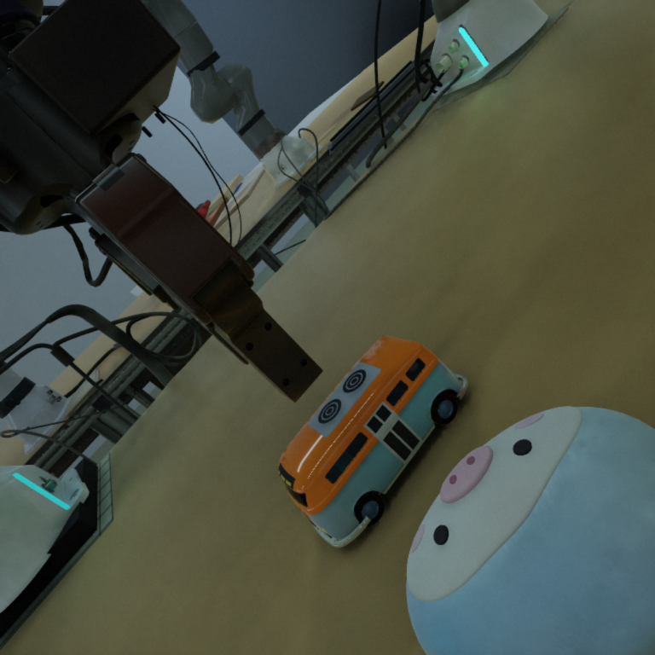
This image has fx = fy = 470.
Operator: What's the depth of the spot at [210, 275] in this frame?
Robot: 16.6 centimeters
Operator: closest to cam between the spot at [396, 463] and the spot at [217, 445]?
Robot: The spot at [396, 463]
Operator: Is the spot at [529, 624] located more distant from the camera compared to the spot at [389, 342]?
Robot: No
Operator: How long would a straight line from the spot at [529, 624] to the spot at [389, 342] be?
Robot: 17.6 centimeters
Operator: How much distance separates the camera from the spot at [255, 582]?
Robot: 30.3 centimeters
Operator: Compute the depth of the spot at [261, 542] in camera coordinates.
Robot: 32.7 centimeters
